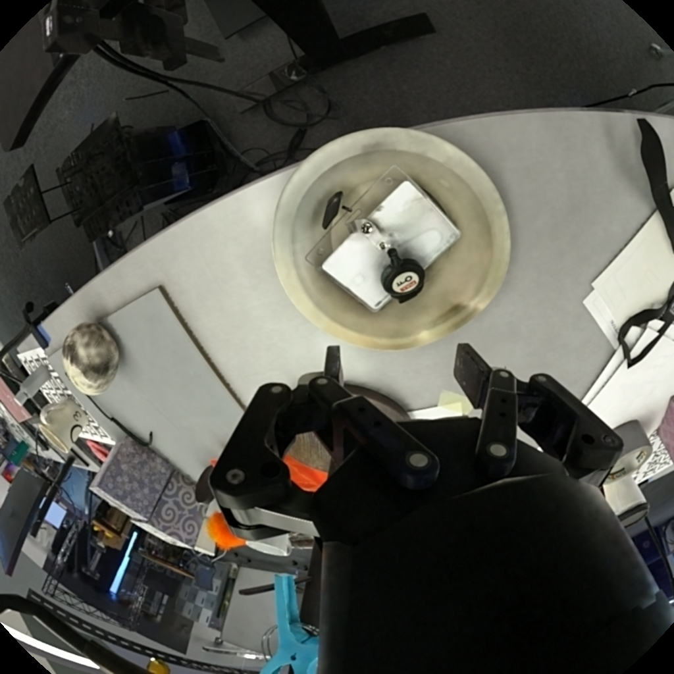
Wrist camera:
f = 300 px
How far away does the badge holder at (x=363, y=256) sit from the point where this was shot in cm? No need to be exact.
roughly 20 centimeters
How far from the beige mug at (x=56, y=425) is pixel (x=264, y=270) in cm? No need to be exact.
roughly 58 centimeters
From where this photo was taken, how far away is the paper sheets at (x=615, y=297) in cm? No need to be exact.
roughly 20 centimeters
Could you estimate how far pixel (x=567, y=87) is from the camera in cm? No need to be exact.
roughly 52 centimeters
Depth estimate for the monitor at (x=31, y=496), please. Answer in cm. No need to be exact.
roughly 46 centimeters
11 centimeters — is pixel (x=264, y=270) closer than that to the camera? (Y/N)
N
